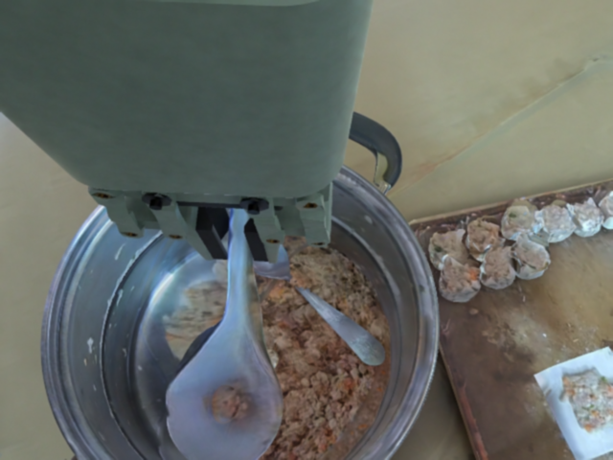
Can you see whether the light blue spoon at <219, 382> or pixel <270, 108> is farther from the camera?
the light blue spoon at <219, 382>
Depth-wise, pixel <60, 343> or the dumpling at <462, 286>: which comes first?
pixel <60, 343>
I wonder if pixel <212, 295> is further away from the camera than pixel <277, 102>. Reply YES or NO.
YES
